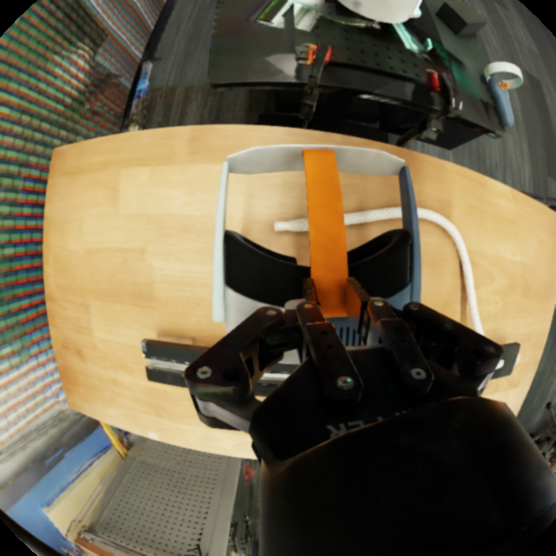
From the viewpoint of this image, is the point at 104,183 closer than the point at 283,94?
Yes

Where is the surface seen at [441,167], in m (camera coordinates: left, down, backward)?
(-0.271, -0.183, -0.331)

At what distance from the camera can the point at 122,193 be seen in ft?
1.133

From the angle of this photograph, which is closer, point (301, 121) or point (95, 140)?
point (95, 140)

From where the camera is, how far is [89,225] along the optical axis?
13.92 inches

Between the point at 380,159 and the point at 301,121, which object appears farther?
the point at 301,121

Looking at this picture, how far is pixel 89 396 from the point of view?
410 millimetres

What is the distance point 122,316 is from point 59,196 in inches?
10.82

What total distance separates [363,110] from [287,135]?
0.755 meters

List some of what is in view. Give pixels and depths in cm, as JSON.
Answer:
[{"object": "white rope", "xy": [445, 224], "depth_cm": 33.1}, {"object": "hand controller", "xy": [503, 102], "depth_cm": 27.4}]

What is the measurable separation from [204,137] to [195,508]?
1111 millimetres

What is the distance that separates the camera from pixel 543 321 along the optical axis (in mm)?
370

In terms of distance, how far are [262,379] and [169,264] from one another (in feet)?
0.714

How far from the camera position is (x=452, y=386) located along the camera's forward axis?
6.9cm

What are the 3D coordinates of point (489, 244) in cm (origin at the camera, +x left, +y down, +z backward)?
(-38.7, -6.1, -34.8)

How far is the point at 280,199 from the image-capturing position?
346 mm

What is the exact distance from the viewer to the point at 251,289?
18.0 cm

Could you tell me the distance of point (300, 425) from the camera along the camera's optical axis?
0.063m
